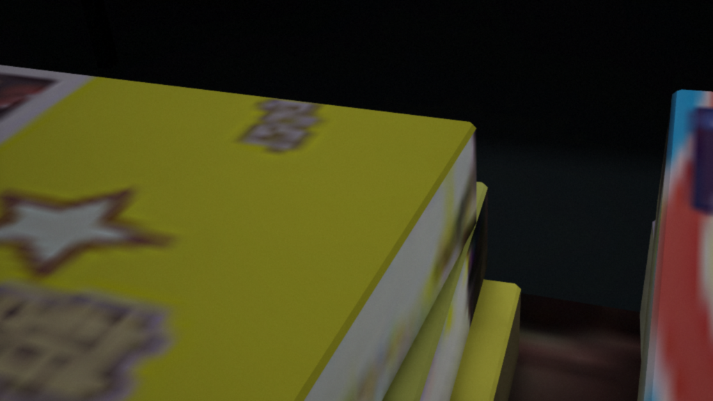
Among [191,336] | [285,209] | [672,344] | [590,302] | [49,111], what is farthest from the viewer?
[590,302]

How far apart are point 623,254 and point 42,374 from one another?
117.9 cm

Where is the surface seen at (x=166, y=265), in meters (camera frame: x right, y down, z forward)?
(-0.038, 0.013, 0.166)

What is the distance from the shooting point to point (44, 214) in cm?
18.6

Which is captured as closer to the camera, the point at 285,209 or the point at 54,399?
the point at 54,399

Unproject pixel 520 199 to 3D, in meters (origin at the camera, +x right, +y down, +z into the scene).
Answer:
(0.272, -0.002, 1.378)

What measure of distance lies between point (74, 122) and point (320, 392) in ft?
0.406

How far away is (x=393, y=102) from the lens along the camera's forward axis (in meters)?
1.724

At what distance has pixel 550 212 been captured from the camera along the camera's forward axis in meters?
1.338

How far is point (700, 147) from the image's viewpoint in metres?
0.175

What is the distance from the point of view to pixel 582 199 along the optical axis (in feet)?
4.473

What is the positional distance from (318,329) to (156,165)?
7.6 centimetres

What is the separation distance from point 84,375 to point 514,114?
155.2cm

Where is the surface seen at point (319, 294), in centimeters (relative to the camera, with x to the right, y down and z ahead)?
(-0.7, 1.8, 15.4)

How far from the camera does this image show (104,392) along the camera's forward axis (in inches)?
5.39

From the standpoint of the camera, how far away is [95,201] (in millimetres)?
189

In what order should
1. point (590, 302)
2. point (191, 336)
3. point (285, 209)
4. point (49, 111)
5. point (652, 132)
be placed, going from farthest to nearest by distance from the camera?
point (652, 132) → point (590, 302) → point (49, 111) → point (285, 209) → point (191, 336)

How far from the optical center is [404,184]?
18.5cm

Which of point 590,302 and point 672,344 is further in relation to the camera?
point 590,302

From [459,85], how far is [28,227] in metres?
1.635

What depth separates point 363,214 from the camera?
0.176 meters

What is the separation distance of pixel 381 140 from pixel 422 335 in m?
0.049

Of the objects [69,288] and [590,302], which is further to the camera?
[590,302]
